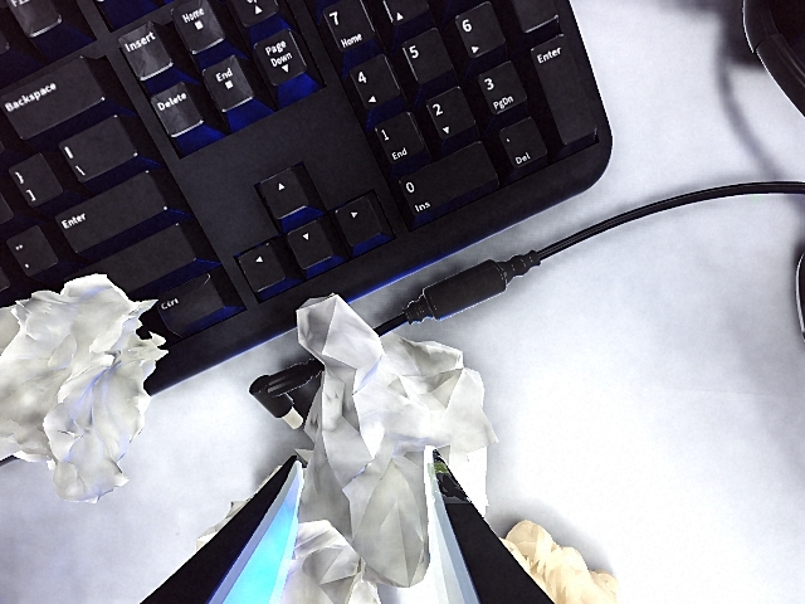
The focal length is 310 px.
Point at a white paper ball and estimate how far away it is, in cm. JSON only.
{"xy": [384, 390], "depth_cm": 9.4}
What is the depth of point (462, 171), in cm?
10.7
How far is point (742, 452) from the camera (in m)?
0.130
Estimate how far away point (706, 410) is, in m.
0.131
